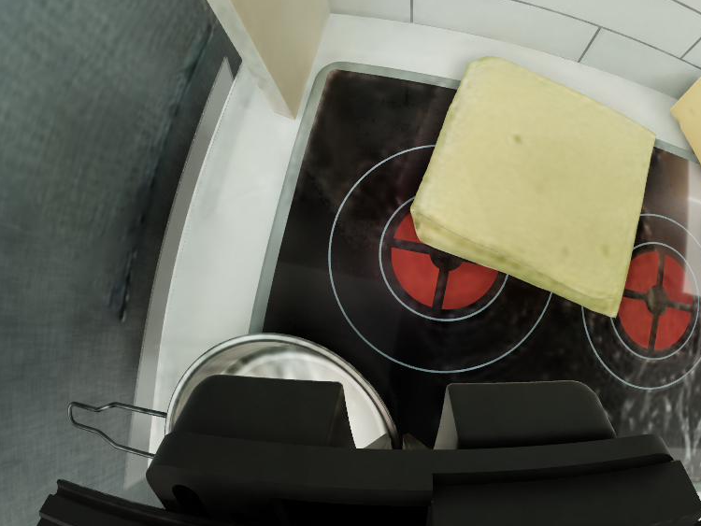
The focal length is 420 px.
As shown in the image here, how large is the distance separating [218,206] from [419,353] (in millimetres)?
123

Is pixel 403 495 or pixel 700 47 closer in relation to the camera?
pixel 403 495

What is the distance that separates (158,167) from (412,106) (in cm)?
20.0

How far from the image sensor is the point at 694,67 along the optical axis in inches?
6.07

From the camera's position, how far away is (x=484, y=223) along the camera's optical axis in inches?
7.05

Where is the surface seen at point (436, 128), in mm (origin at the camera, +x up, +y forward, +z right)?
(66, 195, 41)

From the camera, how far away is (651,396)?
6.49 inches

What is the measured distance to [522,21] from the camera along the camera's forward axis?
0.18 metres

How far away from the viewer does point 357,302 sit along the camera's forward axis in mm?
188

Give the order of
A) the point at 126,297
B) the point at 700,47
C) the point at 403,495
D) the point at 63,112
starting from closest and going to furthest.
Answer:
the point at 403,495
the point at 700,47
the point at 63,112
the point at 126,297

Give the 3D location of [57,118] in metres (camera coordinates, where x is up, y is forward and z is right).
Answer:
(0.079, 0.182, -0.161)

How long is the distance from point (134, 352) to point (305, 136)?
8.73 inches

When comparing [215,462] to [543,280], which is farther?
[543,280]

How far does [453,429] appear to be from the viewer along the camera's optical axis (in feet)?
0.14

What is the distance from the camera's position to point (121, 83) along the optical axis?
0.22m

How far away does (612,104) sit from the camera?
0.626 ft

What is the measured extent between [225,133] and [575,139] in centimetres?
18.0
